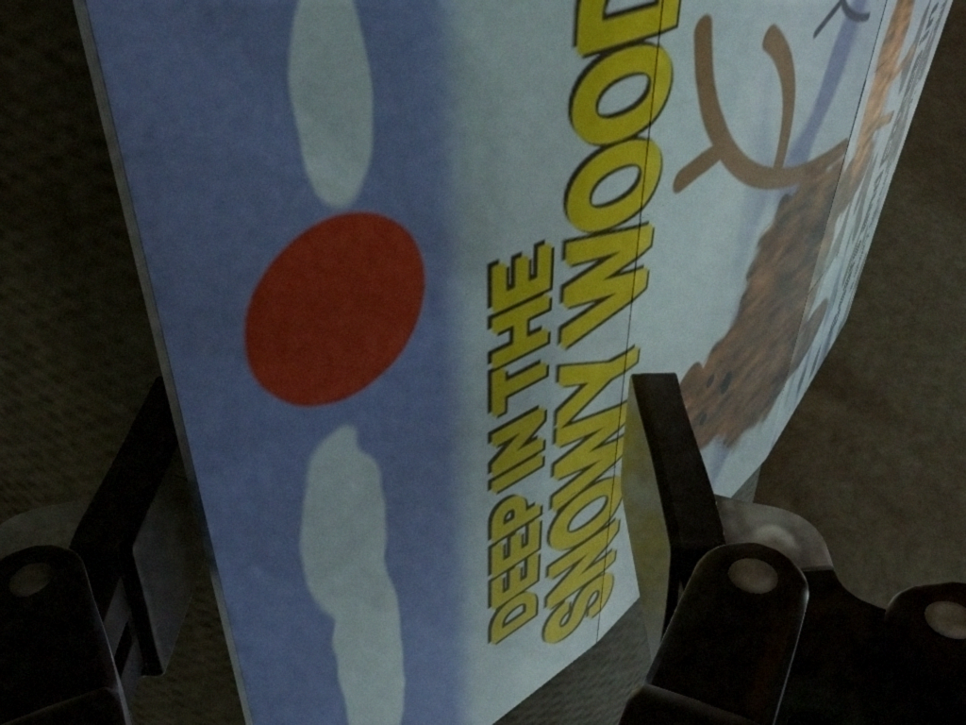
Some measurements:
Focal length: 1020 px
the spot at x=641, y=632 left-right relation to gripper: Right
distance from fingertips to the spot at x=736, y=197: 6.9 cm
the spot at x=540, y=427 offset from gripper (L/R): 1.9 cm to the right
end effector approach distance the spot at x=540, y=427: 0.7 cm
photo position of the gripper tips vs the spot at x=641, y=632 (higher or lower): Higher
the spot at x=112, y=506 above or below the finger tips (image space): Below
